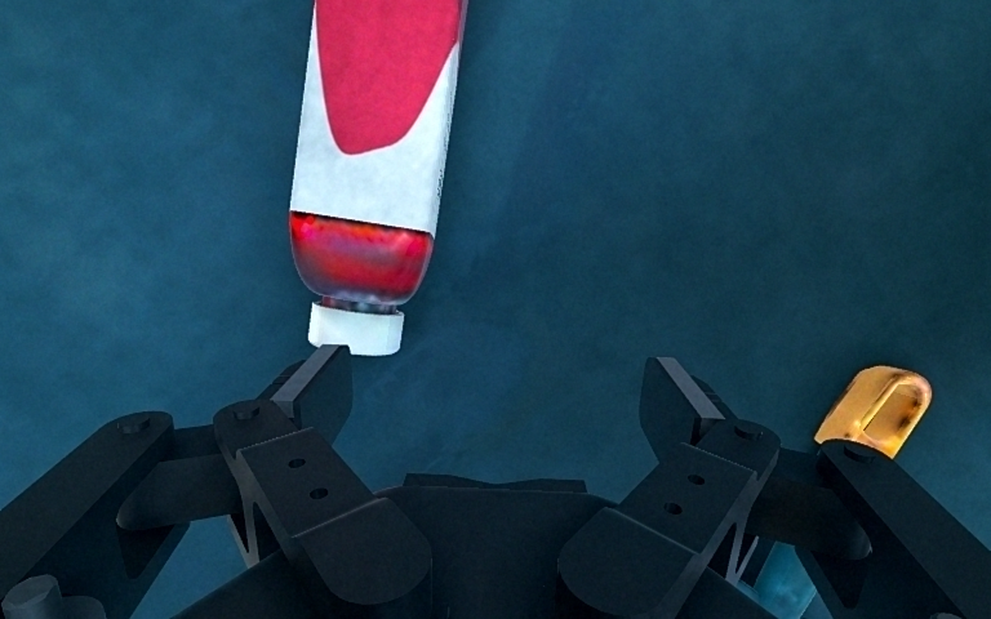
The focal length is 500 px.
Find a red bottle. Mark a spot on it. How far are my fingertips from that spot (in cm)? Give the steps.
Where the fingertips would meet: at (497, 372), depth ≈ 15.2 cm
Red bottle: at (354, 148), depth ≈ 18.4 cm
Forward = object depth - fingertip depth = 18.4 - 15.2 = 3.2 cm
Right of the fingertips ≈ -5.3 cm
Down from the fingertips ≈ -7.8 cm
Distance = √(forward² + right² + down²) = √(3.2² + (-5.3)² + (-7.8)²) = 10.0 cm
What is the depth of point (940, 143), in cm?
26.0
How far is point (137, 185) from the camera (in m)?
0.23
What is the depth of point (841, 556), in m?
0.10
